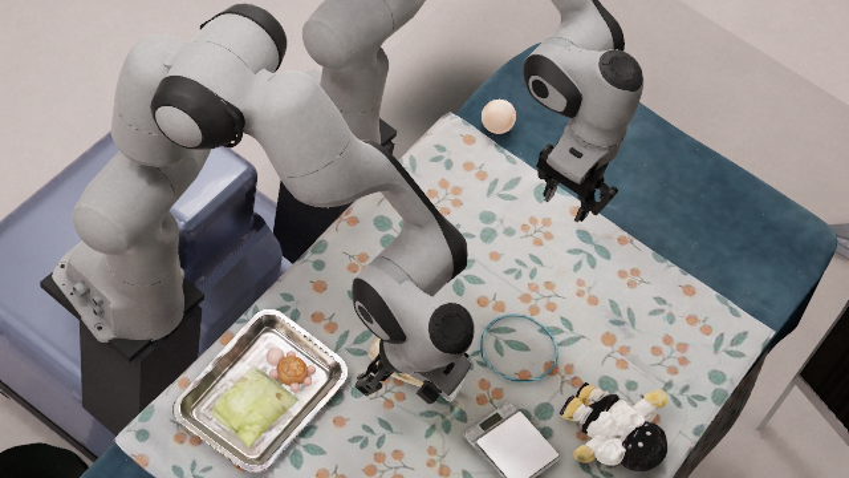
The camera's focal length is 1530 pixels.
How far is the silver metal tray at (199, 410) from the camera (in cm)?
253.2
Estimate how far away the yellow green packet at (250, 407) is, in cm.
255.0
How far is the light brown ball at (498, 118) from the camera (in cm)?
271.0
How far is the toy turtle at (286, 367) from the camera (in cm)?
243.7
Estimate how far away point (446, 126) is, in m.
2.816
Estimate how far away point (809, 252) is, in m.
2.787
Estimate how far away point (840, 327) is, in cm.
305.6
